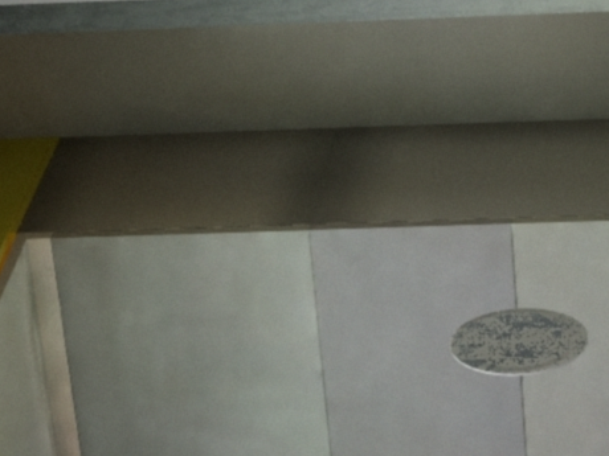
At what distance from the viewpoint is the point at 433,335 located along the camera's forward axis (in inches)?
175.50

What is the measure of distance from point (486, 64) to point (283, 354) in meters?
0.570

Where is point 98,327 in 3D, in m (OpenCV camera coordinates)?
(-0.311, 0.150, 4.519)

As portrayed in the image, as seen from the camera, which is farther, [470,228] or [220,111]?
[220,111]

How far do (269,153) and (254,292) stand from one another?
0.296 metres

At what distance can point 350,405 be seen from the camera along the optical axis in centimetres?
452.7

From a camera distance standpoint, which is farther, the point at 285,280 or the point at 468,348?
the point at 285,280

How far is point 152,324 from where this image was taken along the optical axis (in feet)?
14.784

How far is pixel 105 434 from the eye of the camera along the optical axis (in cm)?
460.2

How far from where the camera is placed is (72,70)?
4751 mm

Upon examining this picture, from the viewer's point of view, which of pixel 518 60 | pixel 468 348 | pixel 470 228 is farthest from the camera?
pixel 518 60

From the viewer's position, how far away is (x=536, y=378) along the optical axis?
4470 mm

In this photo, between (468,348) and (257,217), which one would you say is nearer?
(468,348)

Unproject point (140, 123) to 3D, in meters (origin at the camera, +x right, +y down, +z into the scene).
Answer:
(-0.261, -0.167, 4.778)

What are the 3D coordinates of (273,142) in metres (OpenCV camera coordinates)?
(-0.049, -0.135, 4.707)

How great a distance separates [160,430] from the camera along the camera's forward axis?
4.587 metres

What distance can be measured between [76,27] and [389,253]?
690 millimetres

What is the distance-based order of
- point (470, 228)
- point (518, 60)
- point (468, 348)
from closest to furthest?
point (468, 348)
point (470, 228)
point (518, 60)

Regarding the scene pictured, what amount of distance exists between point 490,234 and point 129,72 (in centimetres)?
71.0

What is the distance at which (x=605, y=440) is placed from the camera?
4.504m

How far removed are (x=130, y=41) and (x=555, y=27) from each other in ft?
2.197

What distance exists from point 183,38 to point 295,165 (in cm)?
28.2

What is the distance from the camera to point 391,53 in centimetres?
467.4
